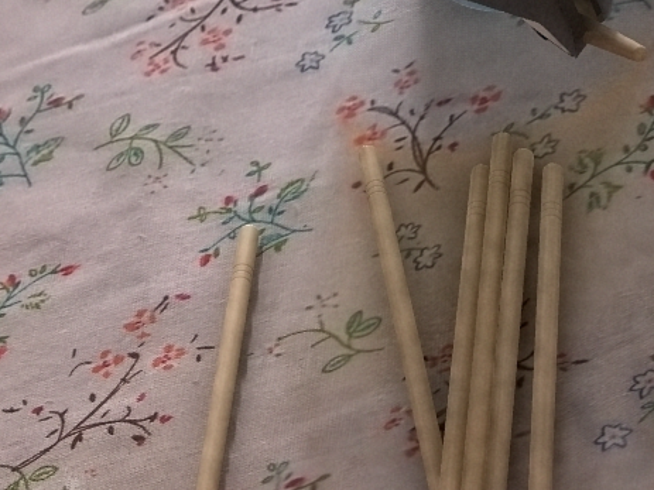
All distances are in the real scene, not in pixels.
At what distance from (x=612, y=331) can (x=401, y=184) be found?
10.6 centimetres

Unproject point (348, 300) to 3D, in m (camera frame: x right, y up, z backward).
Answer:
(0.006, -0.015, -0.832)

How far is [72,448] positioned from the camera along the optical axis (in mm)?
832

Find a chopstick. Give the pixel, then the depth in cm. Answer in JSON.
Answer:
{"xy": [519, 236], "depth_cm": 81.0}

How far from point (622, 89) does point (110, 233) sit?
6.25 inches

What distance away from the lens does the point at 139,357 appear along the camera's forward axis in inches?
33.49

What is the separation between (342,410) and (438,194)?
0.08 metres

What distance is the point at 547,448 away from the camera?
74.5cm

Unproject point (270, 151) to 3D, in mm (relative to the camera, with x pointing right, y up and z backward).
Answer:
(-17, 27, -896)

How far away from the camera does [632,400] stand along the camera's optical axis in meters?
0.75

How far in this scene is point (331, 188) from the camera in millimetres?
870

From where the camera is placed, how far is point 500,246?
2.656 feet

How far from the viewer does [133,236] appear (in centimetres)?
89.0

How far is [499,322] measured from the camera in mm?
787
